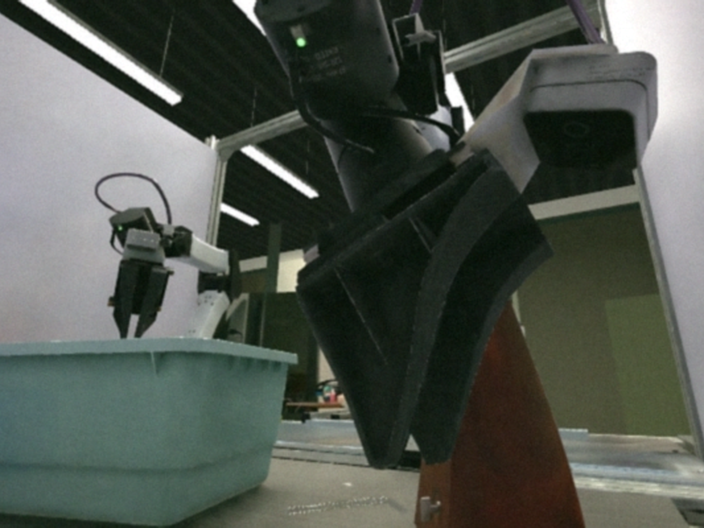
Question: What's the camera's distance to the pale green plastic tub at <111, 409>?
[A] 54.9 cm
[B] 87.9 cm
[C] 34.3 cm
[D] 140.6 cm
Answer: C

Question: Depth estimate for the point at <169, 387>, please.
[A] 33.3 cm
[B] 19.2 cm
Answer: A

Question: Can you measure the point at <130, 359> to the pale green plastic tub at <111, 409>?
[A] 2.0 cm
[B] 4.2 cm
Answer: B

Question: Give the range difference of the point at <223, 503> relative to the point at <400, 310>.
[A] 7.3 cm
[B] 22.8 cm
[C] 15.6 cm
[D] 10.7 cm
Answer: B

